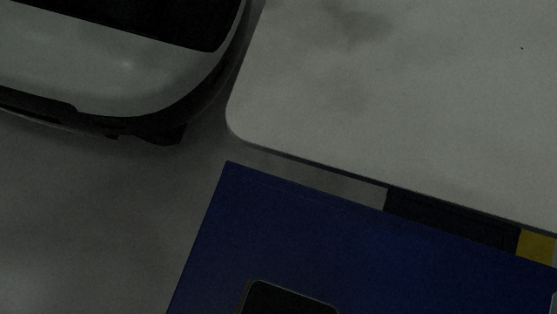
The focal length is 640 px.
Find the distance between the surface at (296, 223) and the surface at (84, 53).
=> 0.79 m
What's the as-the-crow-flies distance from the surface at (244, 130) to the surface at (58, 119)?
=> 0.70 m
Estimate the distance between the camera and the surface at (58, 119).
=> 1.34 m
So which is further, the surface at (296, 223) or the surface at (110, 44)?
=> The surface at (110, 44)
Identify whichever of the surface at (84, 53) and the surface at (160, 133) lies farther from the camera.
=> The surface at (160, 133)
Is the gap between the camera and the surface at (242, 65) smaller than 0.57 m? Return a boolean.
=> False
